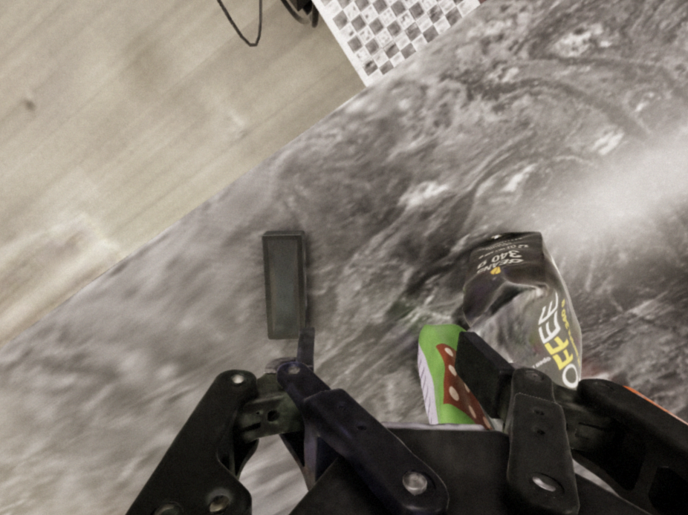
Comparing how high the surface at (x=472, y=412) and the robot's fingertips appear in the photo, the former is lower.
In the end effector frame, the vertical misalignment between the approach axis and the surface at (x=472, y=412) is 108 mm down.
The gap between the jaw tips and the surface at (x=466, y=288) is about 156 mm.
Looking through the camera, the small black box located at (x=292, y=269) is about 349 mm away.
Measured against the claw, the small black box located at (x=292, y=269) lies left.
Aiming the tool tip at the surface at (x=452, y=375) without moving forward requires 86 mm right and 84 mm down.
